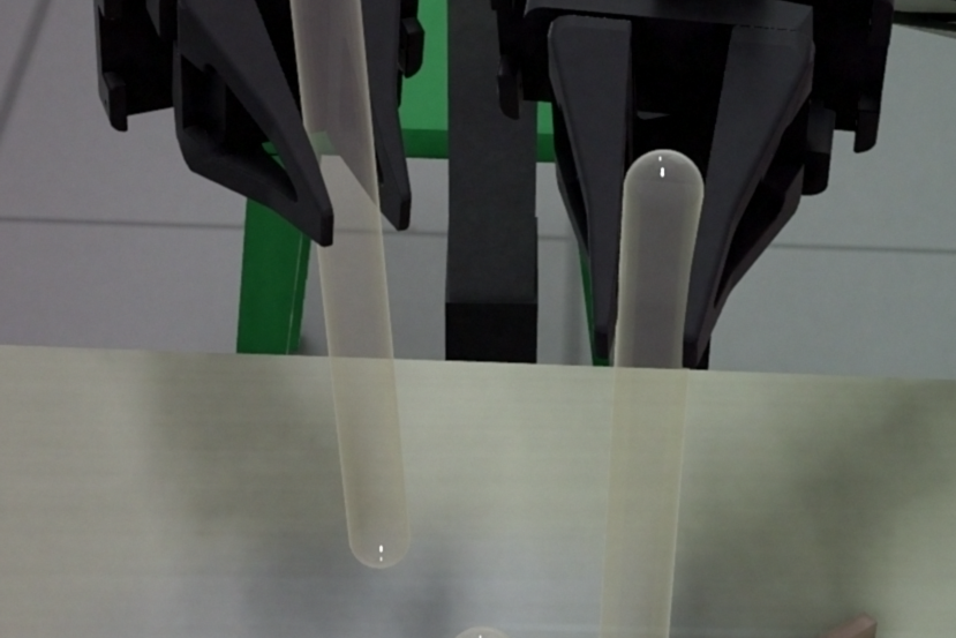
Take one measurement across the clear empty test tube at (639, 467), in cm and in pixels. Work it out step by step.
Physical size: about 1.9 cm
Opposite edges: (608, 465), (681, 470)
Size in the image = sqrt((681 - 608)^2 + (470 - 465)^2) = 73 px
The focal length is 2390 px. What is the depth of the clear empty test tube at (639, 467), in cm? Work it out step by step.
Distance = focal length * physical size / size in the image = 2390 * 1.9 / 73 = 62.2 cm
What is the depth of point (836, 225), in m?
2.387
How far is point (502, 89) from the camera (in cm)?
63.8
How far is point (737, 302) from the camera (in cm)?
228.3
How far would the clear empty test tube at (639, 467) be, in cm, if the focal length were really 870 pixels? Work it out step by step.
Distance = focal length * physical size / size in the image = 870 * 1.9 / 73 = 22.6 cm
